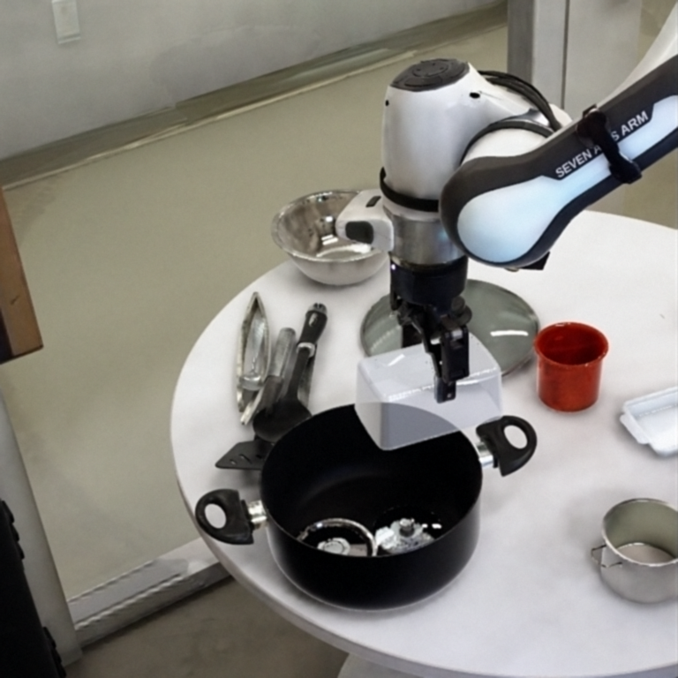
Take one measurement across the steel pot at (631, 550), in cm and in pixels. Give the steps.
Physical size ≈ 11.1 cm
Edge pixels: (634, 499), (634, 602)
Size in the image = 602 - 499 = 103 px
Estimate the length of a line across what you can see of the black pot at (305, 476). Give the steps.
Physical size ≈ 25.5 cm
Edge pixels: (287, 430), (477, 543)
Size in the image = √((477 - 287)² + (543 - 430)²) = 221 px
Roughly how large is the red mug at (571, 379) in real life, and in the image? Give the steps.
Physical size ≈ 11.6 cm
Edge pixels: (571, 322), (571, 412)
Size in the image = 412 - 322 = 90 px
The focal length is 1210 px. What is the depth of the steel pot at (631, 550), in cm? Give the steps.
Distance from the camera = focal length · physical size / size in the image = 1210 · 11.1 / 103 = 130.4 cm
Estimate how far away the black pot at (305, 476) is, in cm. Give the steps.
Distance from the camera = focal length · physical size / size in the image = 1210 · 25.5 / 221 = 139.6 cm
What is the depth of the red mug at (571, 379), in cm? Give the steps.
Distance from the camera = focal length · physical size / size in the image = 1210 · 11.6 / 90 = 156.0 cm
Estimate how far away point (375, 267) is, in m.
1.769
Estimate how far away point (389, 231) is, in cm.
113.3
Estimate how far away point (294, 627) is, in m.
2.211
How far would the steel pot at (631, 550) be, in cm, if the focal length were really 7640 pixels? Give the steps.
Distance from the camera = focal length · physical size / size in the image = 7640 · 11.1 / 103 = 823.3 cm
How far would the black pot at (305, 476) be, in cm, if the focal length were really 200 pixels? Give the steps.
Distance from the camera = focal length · physical size / size in the image = 200 · 25.5 / 221 = 23.1 cm
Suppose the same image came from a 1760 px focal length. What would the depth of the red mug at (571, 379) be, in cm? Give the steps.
Distance from the camera = focal length · physical size / size in the image = 1760 · 11.6 / 90 = 226.8 cm
